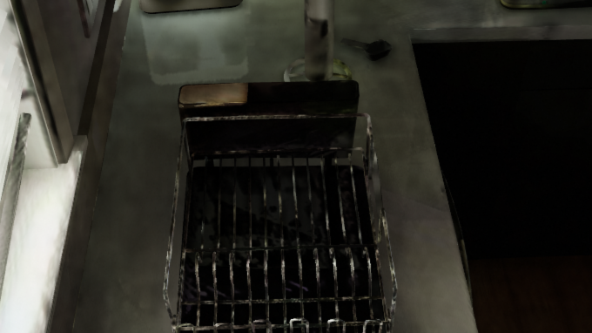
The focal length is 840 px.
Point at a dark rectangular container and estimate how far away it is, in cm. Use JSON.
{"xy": [284, 94], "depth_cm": 142.2}
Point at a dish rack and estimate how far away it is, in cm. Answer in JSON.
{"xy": [289, 236], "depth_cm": 135.3}
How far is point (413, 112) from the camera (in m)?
1.66
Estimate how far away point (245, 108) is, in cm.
137.3
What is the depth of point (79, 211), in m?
1.36
